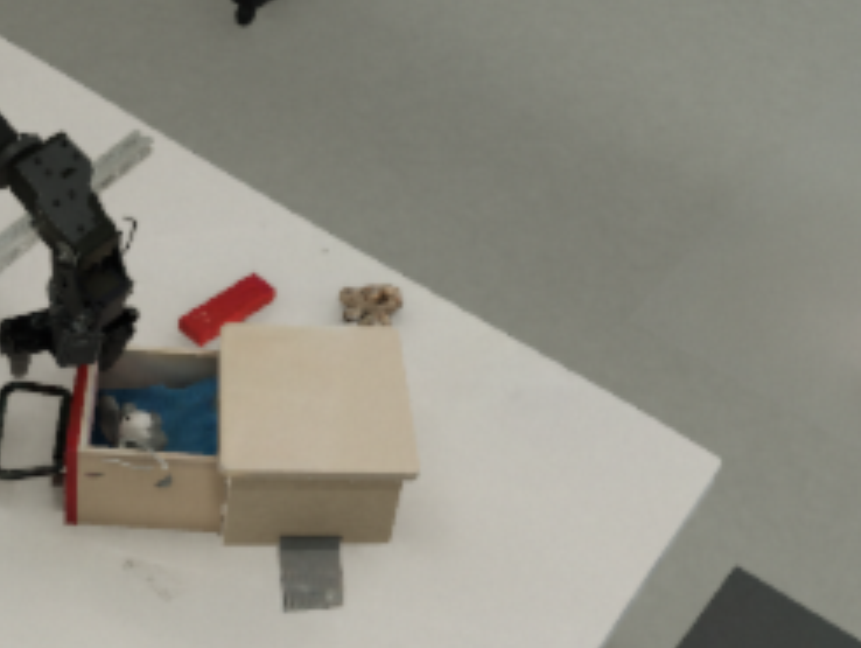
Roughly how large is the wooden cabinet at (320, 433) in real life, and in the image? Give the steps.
Real size: about 16.7 cm
Endpoints: (320, 326), (320, 535)
Size in the image = 535 - 326 = 209 px
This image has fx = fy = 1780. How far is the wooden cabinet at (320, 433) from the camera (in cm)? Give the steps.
Depth = focal length * real size / size in the image = 1780 * 16.7 / 209 = 142.2 cm
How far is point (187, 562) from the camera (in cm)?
137.8
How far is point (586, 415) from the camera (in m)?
1.547
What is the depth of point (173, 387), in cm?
144.1
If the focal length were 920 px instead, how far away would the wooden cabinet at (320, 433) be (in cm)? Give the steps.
Depth = focal length * real size / size in the image = 920 * 16.7 / 209 = 73.5 cm
